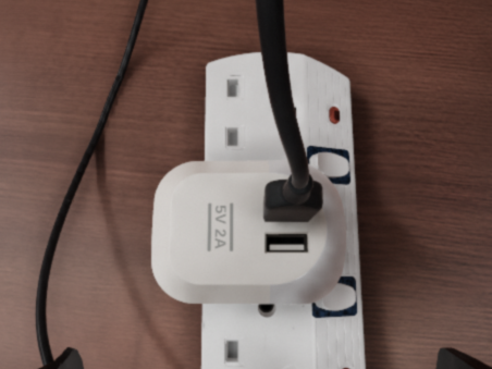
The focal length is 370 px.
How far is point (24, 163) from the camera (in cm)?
18.4
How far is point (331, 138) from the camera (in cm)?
16.0
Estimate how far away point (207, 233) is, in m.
0.116
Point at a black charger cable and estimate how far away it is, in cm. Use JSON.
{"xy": [273, 27], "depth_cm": 4.6}
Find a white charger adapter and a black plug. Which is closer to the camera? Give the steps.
White charger adapter: at (201, 248), depth ≈ 11.5 cm
Black plug: at (285, 205), depth ≈ 8.8 cm
Compare the depths: 8.8 < 11.5
Closer to the camera: black plug
